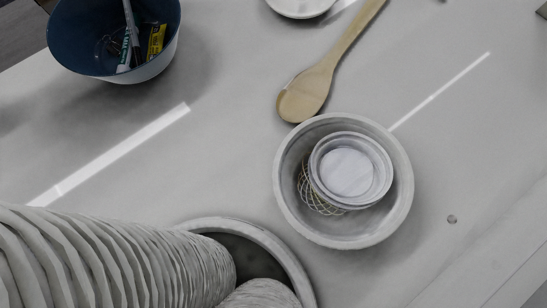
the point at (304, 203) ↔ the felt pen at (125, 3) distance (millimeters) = 384
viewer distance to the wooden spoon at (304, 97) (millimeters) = 412
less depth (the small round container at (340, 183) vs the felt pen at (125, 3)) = small round container
